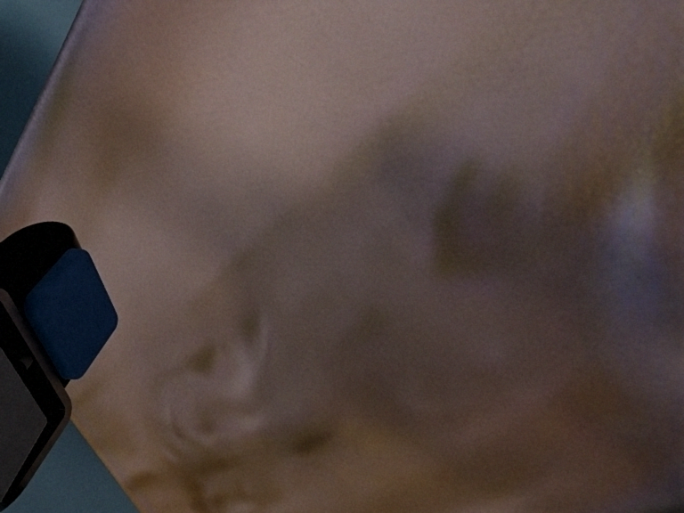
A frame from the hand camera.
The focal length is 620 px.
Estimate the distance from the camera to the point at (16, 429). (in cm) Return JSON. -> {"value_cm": 10.9}
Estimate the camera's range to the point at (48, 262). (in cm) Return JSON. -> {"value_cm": 11.7}
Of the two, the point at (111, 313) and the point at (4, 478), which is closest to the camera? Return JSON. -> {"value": "point at (4, 478)"}
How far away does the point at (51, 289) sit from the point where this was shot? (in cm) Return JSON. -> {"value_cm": 11.3}
